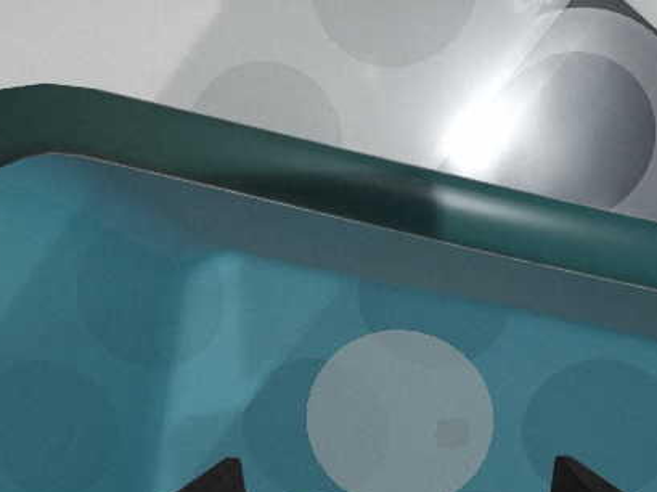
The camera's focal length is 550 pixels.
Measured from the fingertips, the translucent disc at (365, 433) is 2.8 inches away.
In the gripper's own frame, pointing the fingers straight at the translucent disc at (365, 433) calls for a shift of 0.4 inches left and 1.4 inches down.
